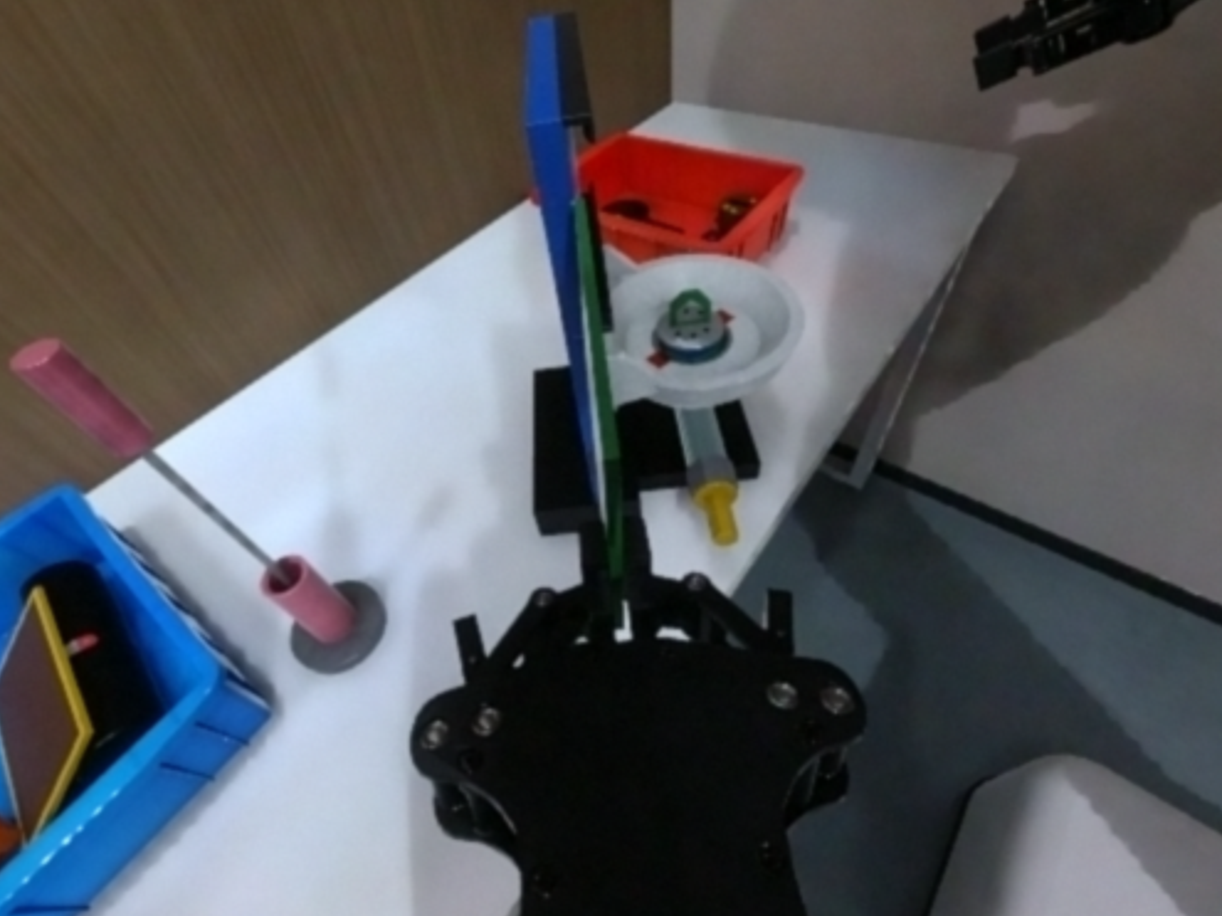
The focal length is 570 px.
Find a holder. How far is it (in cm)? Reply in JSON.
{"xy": [322, 628], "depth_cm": 35.8}
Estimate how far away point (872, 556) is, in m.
1.05
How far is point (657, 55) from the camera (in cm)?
85.9
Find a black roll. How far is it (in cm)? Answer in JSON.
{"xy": [85, 593], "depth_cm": 38.8}
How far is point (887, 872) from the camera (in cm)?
75.9
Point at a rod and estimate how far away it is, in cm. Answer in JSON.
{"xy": [62, 391], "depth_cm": 20.7}
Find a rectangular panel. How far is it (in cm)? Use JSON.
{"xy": [601, 398], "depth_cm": 13.8}
